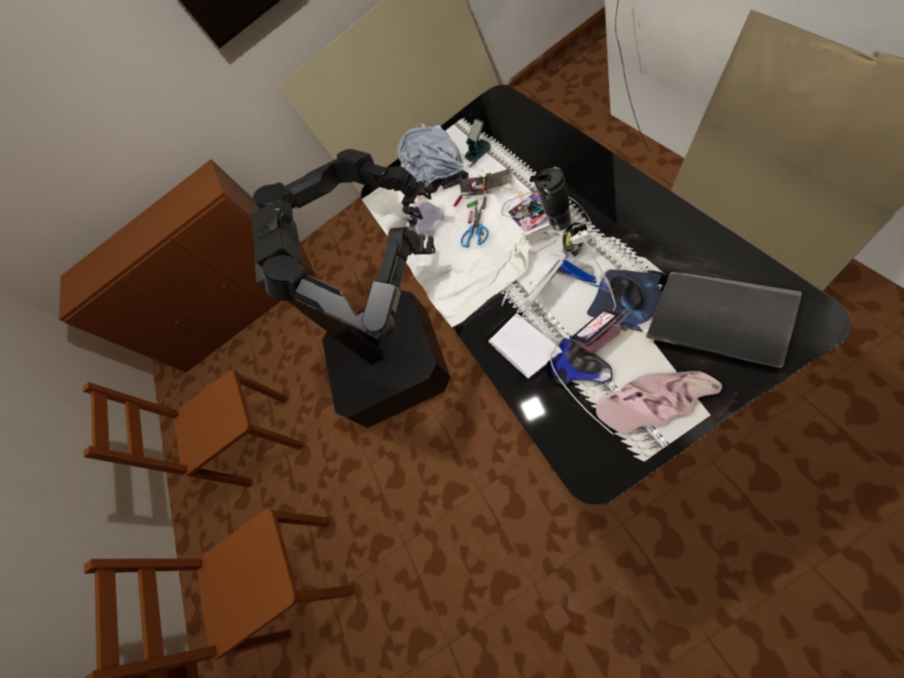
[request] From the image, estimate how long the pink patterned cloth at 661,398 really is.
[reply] 0.32 metres
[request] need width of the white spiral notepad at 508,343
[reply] 0.15 metres
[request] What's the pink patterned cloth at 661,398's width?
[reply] 0.14 metres
